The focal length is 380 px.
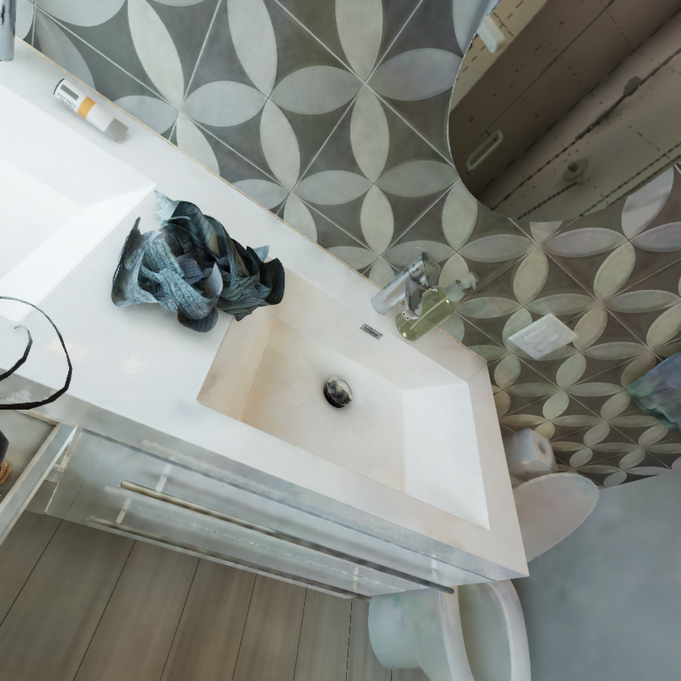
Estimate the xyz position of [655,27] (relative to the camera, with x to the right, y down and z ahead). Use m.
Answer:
(0.412, -0.409, 0.495)

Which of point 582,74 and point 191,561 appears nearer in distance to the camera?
point 582,74

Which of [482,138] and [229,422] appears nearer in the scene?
[229,422]

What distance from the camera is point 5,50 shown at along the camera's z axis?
0.55 m

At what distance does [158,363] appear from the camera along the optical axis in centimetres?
46.3

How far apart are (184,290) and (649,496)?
5.431 feet

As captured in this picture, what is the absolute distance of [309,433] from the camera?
2.299ft

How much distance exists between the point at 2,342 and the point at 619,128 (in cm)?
85.6

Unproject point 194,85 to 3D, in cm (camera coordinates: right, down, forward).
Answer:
(-23.8, -41.6, 61.9)

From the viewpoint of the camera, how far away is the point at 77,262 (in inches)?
18.45

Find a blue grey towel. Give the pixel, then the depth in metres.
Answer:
(228,276), 0.525 metres

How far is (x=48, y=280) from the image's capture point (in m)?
0.46

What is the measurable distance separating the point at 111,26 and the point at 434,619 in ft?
4.98

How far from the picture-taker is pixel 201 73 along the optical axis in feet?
1.99

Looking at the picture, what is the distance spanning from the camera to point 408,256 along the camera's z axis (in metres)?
0.81

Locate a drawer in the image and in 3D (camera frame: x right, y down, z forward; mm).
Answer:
[262,521], at (-126, 294, 615)

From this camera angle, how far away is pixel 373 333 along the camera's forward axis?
809 millimetres

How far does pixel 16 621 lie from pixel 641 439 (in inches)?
69.21

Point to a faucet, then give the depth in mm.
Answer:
[380, 300], 802 mm

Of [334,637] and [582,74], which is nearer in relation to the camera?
[582,74]
